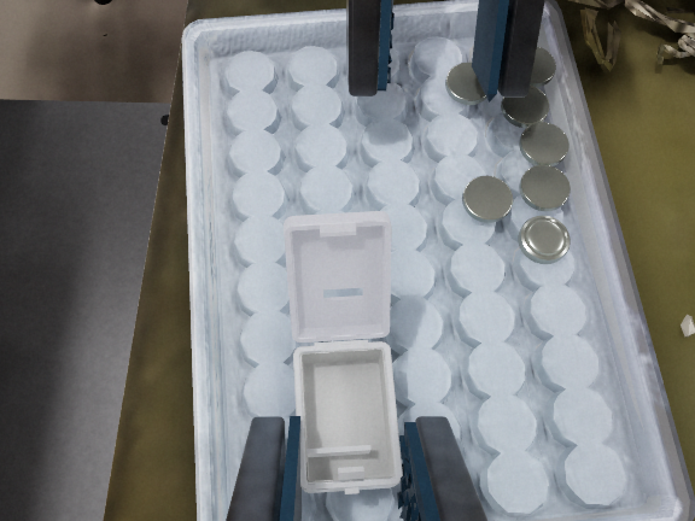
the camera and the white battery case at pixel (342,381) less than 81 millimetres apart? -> No.
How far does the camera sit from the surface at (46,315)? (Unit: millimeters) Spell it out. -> Six hundred eighteen millimetres.
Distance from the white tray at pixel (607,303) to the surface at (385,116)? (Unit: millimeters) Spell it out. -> Sixty-eight millimetres.
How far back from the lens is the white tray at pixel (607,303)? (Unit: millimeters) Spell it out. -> One hundred sixty-one millimetres.
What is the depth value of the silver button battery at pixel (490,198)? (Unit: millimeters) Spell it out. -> One hundred sixty-five millimetres.
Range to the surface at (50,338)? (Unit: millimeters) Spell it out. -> Six hundred eleven millimetres.
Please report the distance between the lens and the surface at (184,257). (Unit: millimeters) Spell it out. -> One hundred seventy-eight millimetres.
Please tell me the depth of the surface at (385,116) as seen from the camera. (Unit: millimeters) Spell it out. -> One hundred seventy-six millimetres.
